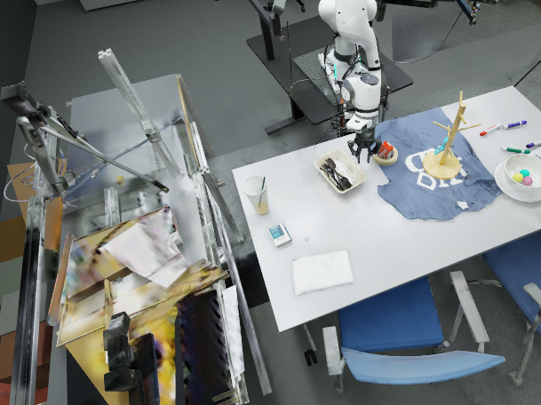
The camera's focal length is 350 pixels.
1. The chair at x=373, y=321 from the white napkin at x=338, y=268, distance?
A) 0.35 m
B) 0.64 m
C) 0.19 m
A) 0.35 m
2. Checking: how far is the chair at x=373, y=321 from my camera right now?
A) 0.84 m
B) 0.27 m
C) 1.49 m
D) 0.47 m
C) 1.49 m
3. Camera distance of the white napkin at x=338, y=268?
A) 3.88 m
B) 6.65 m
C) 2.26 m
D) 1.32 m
D) 1.32 m
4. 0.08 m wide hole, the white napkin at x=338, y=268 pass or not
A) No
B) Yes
A) No
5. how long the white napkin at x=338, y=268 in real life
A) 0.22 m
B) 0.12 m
A) 0.22 m
